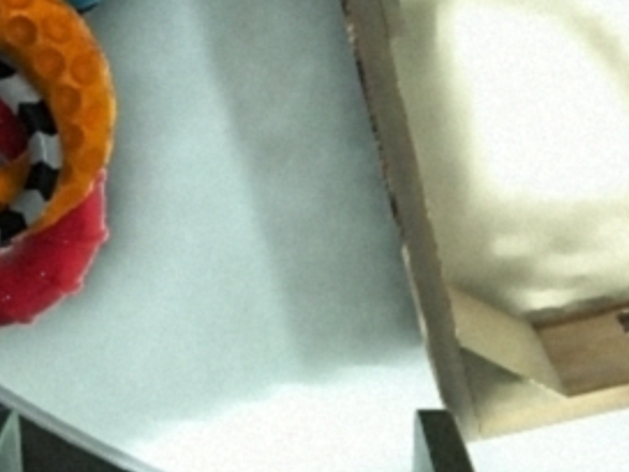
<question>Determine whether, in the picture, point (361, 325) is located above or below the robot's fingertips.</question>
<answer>above</answer>
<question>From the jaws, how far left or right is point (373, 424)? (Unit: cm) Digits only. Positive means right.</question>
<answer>5.1</answer>
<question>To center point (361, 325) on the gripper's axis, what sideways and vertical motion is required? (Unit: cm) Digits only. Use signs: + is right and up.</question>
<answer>4.6, -5.3</answer>
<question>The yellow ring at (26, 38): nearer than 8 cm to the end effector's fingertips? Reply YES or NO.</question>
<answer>NO</answer>
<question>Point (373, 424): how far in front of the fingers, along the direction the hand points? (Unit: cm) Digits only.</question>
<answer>16.1</answer>
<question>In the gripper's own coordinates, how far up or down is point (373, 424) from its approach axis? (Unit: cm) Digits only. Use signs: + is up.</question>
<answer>-9.5</answer>
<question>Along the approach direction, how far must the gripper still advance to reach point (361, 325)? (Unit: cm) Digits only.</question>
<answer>15.9</answer>
